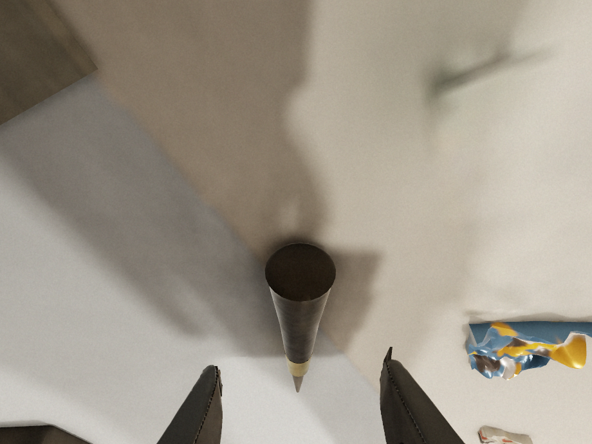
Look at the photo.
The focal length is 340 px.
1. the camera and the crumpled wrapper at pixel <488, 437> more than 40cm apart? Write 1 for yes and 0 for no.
0
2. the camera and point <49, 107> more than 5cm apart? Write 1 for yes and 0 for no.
1
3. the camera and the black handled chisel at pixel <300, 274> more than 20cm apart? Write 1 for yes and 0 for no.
0
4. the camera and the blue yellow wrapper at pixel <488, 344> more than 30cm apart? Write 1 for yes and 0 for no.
0
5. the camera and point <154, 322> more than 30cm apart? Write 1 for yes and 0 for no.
0
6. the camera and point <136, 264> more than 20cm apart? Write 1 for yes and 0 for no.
0
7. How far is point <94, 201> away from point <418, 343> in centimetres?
12.5cm
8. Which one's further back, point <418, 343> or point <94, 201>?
point <418, 343>
